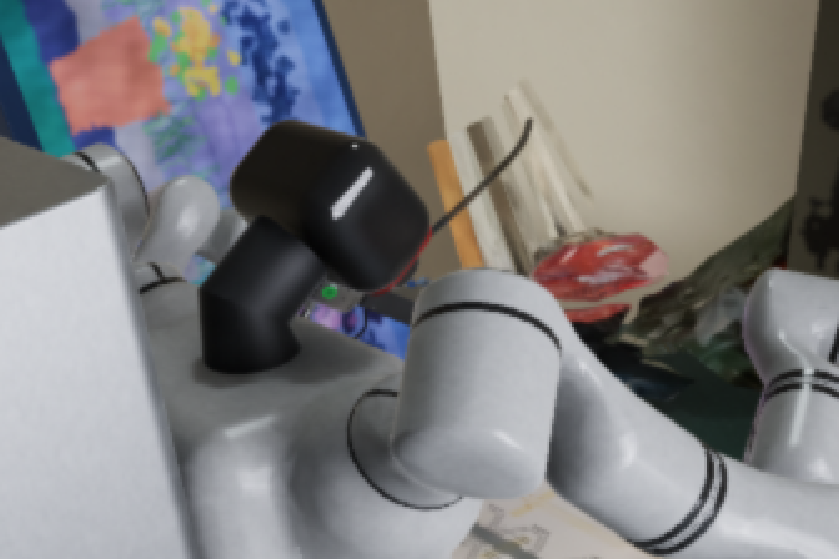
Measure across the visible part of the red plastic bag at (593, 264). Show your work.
Real size ≈ 15.8 cm
Edges: (531, 264), (666, 264)
Apparent size = 666 − 531 = 135 px
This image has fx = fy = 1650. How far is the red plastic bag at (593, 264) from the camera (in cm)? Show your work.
Depth = focal length × real size ÷ apparent size = 1650 × 15.8 ÷ 135 = 193.1 cm
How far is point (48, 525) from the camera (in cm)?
93.3
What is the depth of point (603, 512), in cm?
90.7
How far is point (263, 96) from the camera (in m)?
1.819
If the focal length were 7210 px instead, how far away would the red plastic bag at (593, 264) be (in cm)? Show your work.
Depth = focal length × real size ÷ apparent size = 7210 × 15.8 ÷ 135 = 843.8 cm
